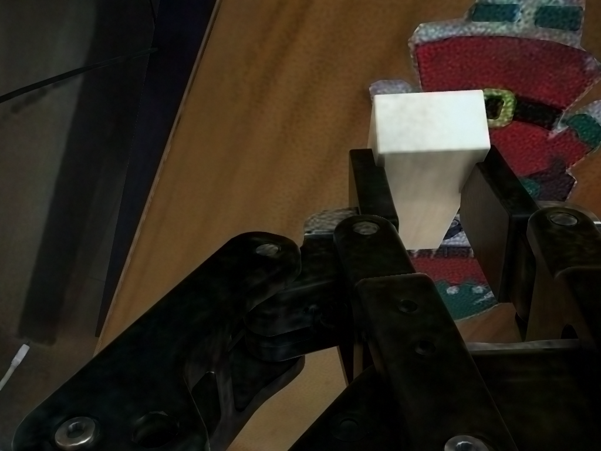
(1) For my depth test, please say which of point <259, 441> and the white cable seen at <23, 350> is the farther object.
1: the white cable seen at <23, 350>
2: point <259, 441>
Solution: 1: the white cable seen at <23, 350>
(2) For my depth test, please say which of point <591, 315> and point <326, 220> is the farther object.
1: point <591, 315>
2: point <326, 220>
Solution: 2: point <326, 220>
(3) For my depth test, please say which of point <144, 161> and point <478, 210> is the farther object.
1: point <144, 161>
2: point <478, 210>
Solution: 1: point <144, 161>
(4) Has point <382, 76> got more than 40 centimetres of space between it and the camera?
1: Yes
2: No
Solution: 2: No
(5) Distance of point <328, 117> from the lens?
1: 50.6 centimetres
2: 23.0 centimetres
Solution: 2: 23.0 centimetres
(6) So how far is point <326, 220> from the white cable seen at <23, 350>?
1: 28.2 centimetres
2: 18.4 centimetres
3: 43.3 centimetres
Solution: 3: 43.3 centimetres
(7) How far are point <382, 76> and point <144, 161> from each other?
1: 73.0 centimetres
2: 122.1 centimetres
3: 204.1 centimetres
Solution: 1: 73.0 centimetres
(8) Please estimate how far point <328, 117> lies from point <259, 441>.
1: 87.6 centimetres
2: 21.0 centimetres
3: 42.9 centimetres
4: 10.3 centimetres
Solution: 2: 21.0 centimetres
